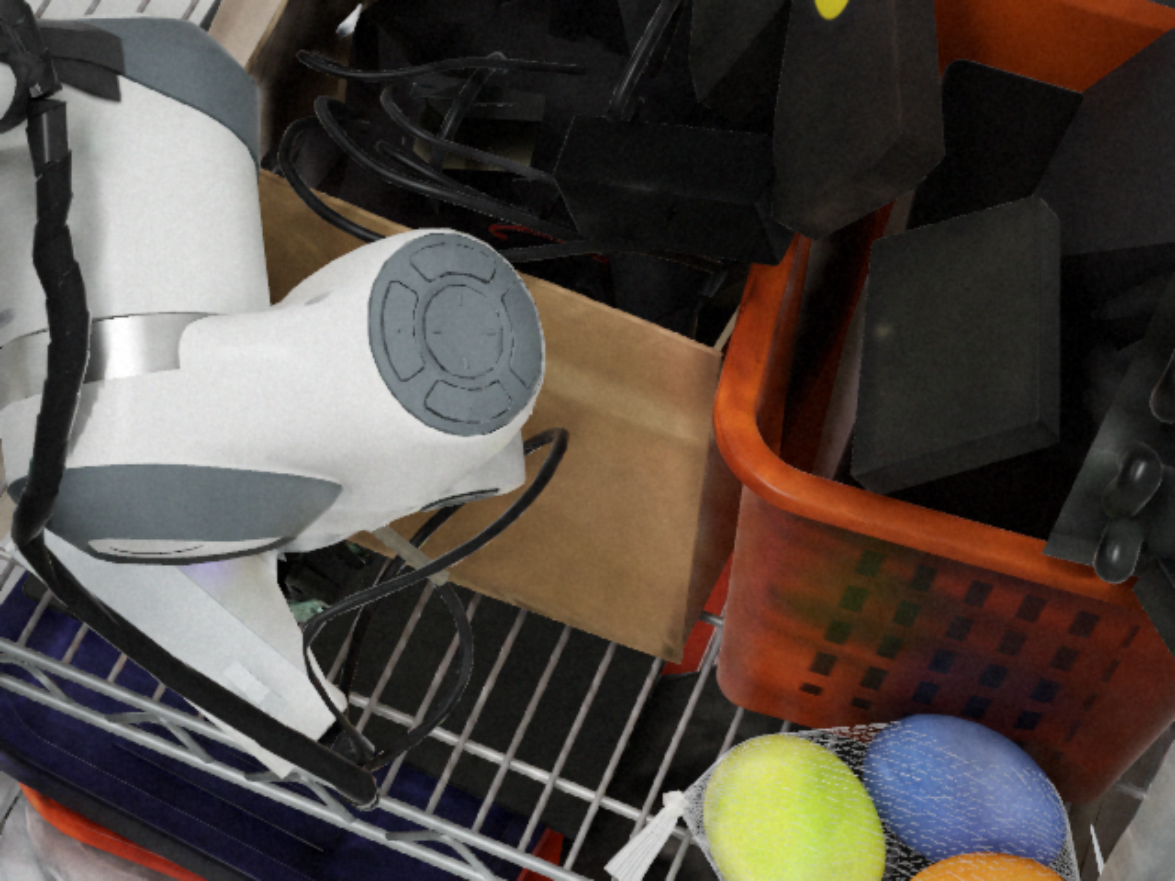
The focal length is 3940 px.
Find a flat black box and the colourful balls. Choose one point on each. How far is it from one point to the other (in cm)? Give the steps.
Flat black box: at (827, 177), depth ≈ 146.2 cm
Colourful balls: at (794, 795), depth ≈ 155.8 cm
Offset in the image plane ≈ 23.8 cm
Depth offset = 155.8 - 146.2 = 9.6 cm
Distance = sqrt(offset in the image plane^2 + depth offset^2) = sqrt(23.8^2 + 9.6^2) = 25.7 cm
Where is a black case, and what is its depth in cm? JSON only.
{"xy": [940, 345], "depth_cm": 144.7}
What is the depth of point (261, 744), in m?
1.385
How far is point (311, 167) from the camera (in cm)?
155.8
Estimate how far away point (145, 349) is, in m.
1.289
